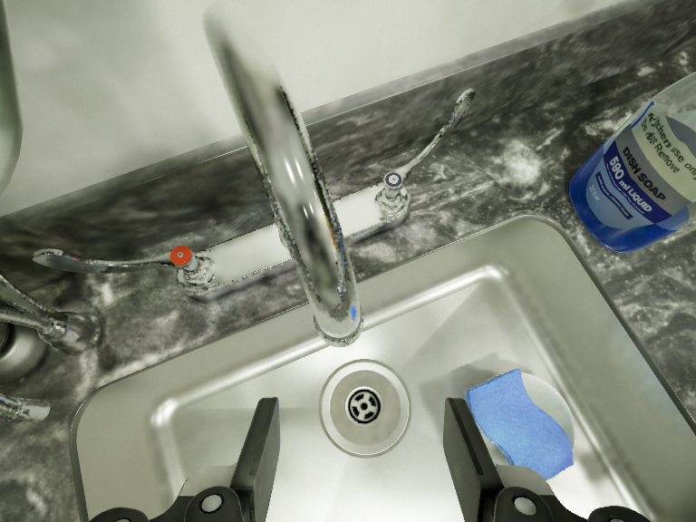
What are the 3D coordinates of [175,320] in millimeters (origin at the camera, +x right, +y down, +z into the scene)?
(-173, 59, 393)

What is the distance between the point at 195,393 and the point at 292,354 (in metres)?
0.131

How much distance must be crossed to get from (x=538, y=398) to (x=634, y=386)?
4.05 inches

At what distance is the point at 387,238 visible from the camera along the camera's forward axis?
16.54 inches

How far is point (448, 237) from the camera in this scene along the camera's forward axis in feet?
1.376

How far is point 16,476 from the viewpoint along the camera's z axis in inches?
13.68

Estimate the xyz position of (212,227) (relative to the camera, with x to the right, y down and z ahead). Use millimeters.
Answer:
(-147, -36, 428)

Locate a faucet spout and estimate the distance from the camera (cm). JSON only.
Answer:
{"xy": [240, 61], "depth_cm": 11.4}

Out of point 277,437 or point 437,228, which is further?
point 437,228

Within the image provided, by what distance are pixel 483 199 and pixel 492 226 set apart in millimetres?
33

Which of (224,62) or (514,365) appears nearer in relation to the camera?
(224,62)

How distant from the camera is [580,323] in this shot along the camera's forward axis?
454 mm

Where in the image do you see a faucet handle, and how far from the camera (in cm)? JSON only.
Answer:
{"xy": [180, 256], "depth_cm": 34.2}

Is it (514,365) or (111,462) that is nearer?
(111,462)

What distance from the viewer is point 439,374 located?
513mm

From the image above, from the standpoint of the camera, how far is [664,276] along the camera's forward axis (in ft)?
1.316

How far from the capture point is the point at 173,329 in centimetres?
39.0

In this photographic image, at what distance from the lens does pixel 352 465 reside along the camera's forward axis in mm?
479

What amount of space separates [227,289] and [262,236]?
0.208 feet
